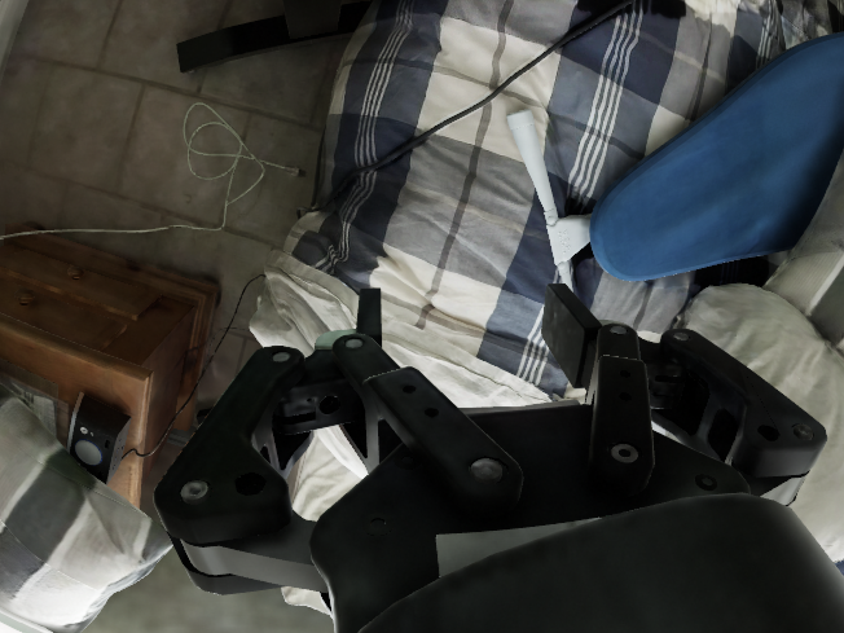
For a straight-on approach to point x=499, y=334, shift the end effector 0.114 meters to the right and 0.210 meters down.
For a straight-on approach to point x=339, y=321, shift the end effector 0.083 meters to the left and 0.195 meters down.
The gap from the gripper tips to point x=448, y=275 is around 0.397 meters.
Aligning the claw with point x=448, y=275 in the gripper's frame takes 0.048 meters to the right and 0.133 meters down.
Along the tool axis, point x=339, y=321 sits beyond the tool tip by 0.372 meters.
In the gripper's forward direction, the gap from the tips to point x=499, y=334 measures 0.361 meters.
